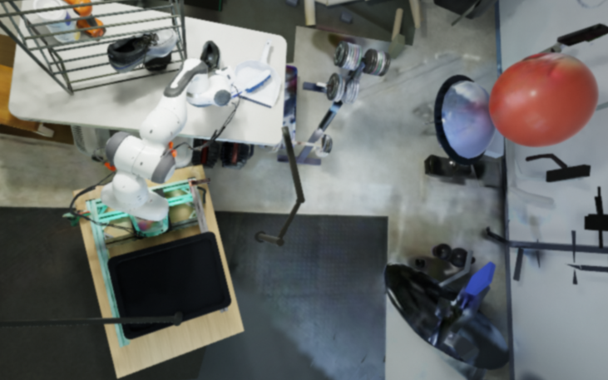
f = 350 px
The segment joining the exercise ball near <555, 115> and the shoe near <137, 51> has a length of 2.1 m.
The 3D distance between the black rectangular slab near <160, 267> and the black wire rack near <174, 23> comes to 1.1 m.
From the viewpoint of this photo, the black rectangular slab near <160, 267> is 1.6 m away.
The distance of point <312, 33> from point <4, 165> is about 2.4 m.
